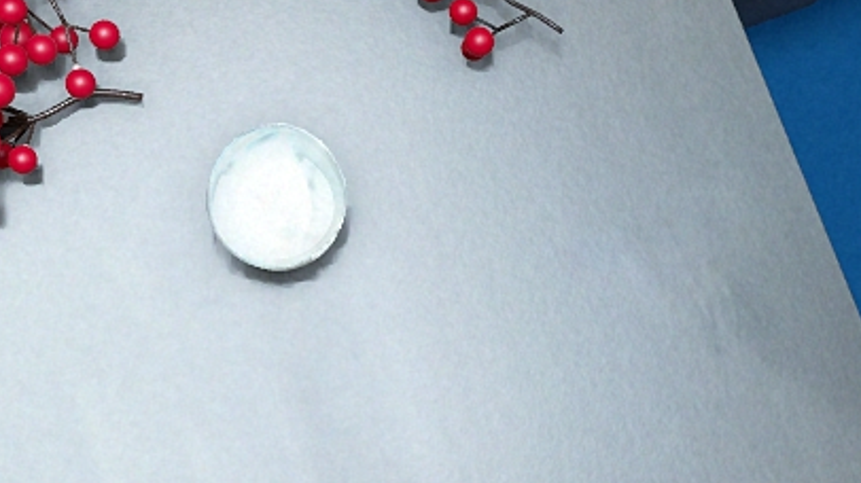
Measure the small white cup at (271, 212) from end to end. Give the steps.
True size ≈ 6.2 cm
Edge pixels: (254, 264), (300, 127)
Size in the image = √((300 − 254)² + (264 − 127)²) = 145 px
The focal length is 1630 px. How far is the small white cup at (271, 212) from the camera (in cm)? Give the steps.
Depth = focal length × true size / size in the image = 1630 × 6.2 / 145 = 69.7 cm
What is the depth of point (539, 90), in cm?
75.6
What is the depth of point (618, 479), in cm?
73.5
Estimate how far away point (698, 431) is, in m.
0.744
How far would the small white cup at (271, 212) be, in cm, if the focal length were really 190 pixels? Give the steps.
Depth = focal length × true size / size in the image = 190 × 6.2 / 145 = 8.1 cm
